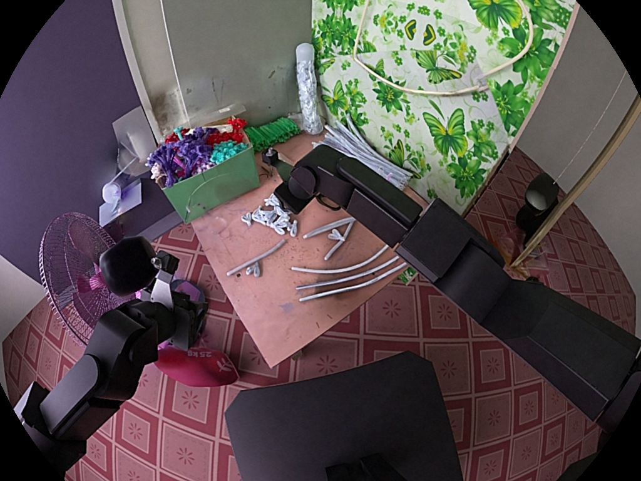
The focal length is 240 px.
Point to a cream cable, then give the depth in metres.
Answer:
(399,87), 0.489 metres

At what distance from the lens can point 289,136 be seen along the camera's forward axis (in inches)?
31.18

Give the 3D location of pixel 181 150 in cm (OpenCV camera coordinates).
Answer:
(-32.1, -20.8, 47.0)

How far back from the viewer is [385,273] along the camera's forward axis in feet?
1.738

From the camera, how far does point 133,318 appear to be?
24.1 centimetres

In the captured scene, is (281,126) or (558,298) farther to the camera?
(281,126)

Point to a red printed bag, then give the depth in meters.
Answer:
(170, 361), 0.601 meters

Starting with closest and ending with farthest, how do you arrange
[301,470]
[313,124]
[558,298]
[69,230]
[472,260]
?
[558,298], [472,260], [69,230], [301,470], [313,124]

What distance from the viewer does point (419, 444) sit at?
46.0 centimetres

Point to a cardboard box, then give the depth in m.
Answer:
(233,176), 0.572 m

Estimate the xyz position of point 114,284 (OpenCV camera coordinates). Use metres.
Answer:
(-0.512, 0.110, 0.442)

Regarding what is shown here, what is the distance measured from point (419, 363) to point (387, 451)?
0.273m

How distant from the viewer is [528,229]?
3.794 feet

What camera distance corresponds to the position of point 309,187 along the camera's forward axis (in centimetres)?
40.2

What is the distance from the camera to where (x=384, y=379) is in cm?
57.0

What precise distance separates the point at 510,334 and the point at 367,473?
0.503 metres

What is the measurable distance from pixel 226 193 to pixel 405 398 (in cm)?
74.2

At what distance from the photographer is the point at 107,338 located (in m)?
0.183

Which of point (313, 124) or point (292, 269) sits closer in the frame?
point (292, 269)

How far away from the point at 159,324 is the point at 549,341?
445 mm
